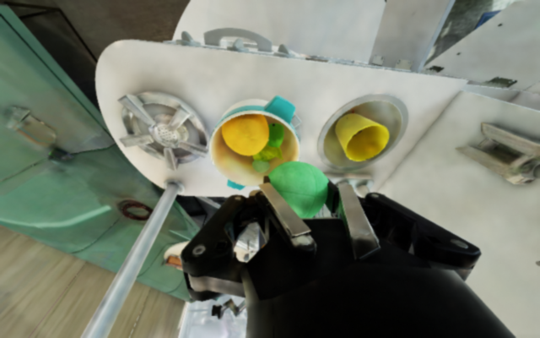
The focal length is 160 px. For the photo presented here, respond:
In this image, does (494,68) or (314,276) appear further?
(494,68)

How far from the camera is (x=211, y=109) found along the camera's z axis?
0.256 m

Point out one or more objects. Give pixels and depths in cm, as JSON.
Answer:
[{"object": "yellow cup", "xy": [378, 133], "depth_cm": 30.1}]

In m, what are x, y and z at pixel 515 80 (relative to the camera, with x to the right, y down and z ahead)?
(0.575, -0.207, 0.367)

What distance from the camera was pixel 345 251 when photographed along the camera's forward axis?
72mm

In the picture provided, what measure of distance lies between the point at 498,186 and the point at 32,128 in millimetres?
2059

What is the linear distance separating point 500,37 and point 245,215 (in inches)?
33.27

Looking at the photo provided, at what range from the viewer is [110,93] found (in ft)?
0.766

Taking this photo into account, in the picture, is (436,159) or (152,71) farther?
(436,159)

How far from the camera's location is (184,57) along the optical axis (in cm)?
20.9

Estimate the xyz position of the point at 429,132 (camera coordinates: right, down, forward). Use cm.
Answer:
(30.3, -6.9, 29.6)

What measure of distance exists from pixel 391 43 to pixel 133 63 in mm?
524

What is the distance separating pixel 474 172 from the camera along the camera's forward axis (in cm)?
23.4

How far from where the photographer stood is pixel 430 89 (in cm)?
25.2

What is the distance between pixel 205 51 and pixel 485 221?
1.482 ft

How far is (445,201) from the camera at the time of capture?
0.267 meters

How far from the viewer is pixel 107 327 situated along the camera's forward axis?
0.631 ft

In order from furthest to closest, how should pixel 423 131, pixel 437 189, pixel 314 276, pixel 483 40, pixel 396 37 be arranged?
pixel 483 40 → pixel 396 37 → pixel 423 131 → pixel 437 189 → pixel 314 276
